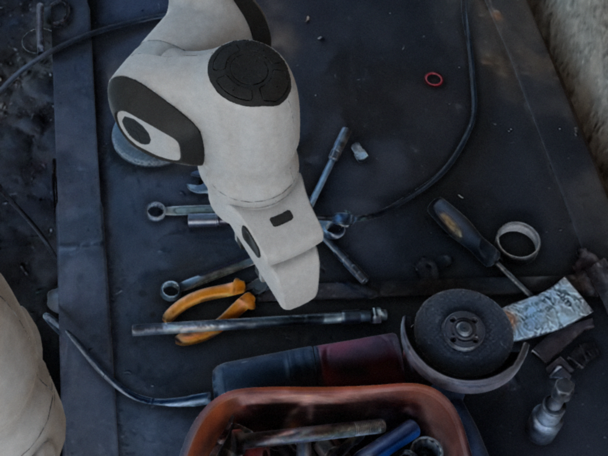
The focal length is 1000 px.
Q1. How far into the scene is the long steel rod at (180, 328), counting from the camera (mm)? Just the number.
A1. 1075

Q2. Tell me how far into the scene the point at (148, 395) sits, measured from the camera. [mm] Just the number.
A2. 1061

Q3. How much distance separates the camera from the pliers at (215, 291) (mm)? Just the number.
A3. 1116

